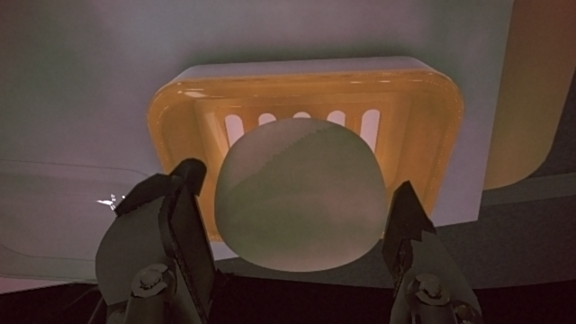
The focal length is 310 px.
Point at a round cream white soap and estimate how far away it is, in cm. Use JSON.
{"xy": [314, 164], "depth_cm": 9.5}
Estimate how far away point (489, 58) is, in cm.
14.2
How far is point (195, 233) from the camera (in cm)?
10.6
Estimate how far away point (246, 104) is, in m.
0.15
